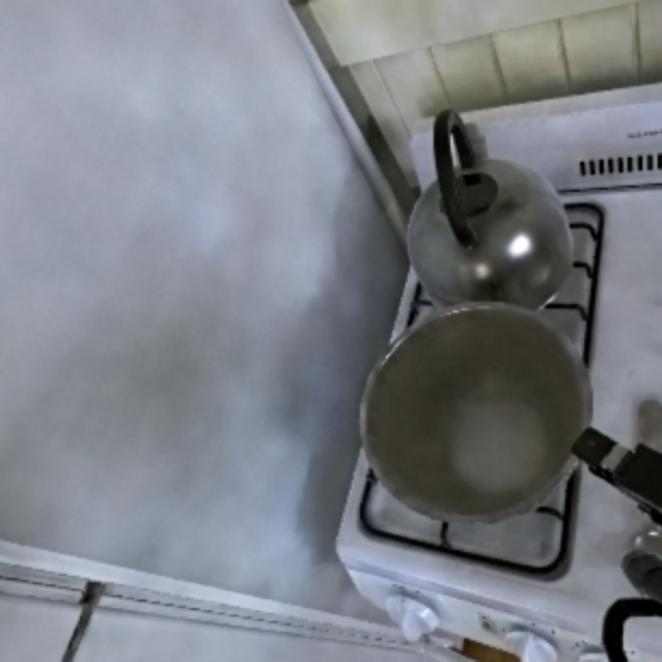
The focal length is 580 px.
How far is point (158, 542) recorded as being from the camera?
552mm

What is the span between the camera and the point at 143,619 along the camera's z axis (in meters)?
0.542

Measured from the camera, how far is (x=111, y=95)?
0.478m

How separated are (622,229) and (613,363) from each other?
0.596ft

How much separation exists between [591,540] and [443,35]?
0.610 m

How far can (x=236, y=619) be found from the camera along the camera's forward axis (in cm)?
66.3

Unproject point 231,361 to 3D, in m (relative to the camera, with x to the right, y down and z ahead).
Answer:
(-0.104, 0.031, 0.628)

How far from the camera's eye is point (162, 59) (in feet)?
1.712

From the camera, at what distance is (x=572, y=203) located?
738 millimetres

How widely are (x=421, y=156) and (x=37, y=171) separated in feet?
1.730

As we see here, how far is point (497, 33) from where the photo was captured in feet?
2.333

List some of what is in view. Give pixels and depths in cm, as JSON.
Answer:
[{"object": "silver kettle", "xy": [477, 255], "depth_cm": 59.9}, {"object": "round metal container", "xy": [501, 419], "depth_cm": 61.6}]

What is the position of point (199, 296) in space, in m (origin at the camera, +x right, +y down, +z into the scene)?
(-0.128, -0.035, 0.580)

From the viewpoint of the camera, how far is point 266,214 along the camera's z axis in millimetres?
666

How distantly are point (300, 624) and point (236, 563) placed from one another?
19.9cm
